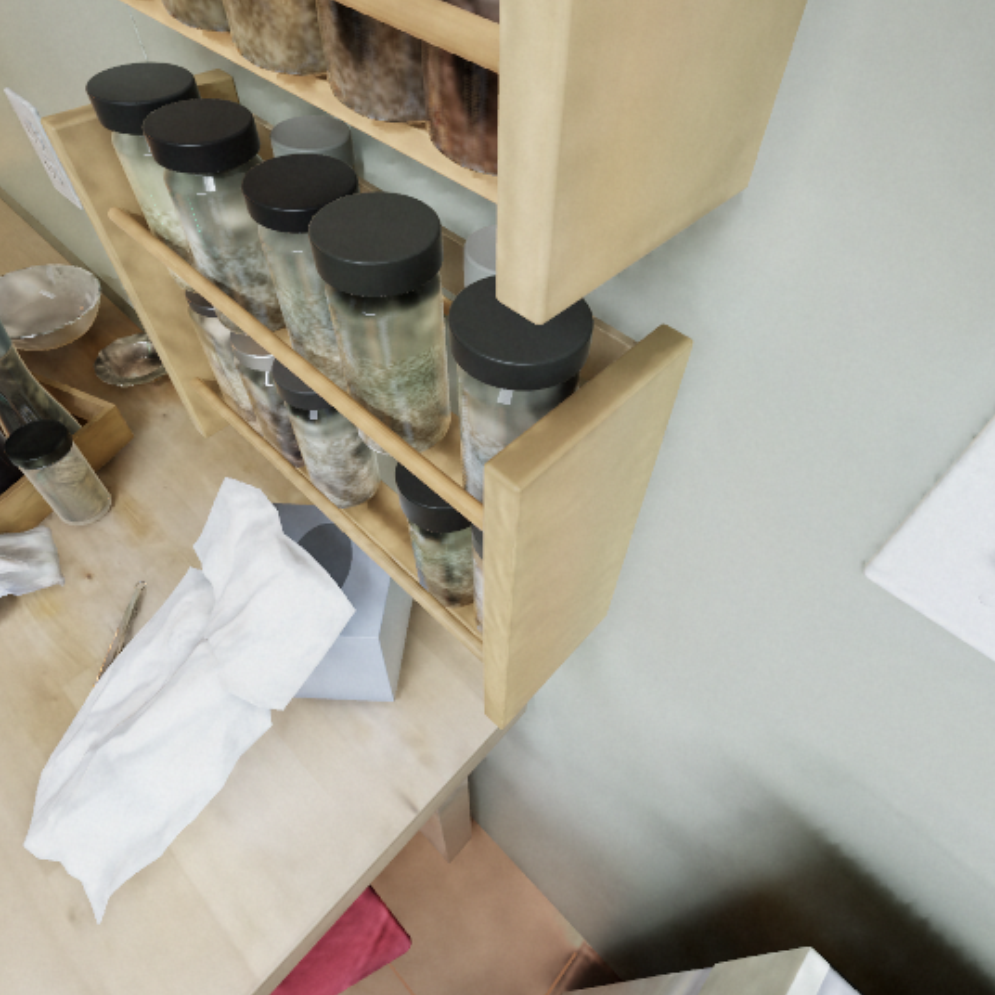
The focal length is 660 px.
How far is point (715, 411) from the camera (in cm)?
26.2
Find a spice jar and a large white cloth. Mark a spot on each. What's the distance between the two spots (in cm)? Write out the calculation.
Spice jar: at (387, 240), depth ≈ 23.7 cm
Large white cloth: at (167, 719), depth ≈ 43.3 cm
Difference across the image ≈ 31.4 cm
Depth difference = 43.3 − 23.7 = 19.6 cm
Distance = √(difference across the image² + depth difference²) = √(31.4² + 19.6²) = 37.0 cm
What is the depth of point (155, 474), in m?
0.70
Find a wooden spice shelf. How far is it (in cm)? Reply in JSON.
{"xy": [598, 468], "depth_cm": 24.2}
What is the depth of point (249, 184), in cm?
26.6
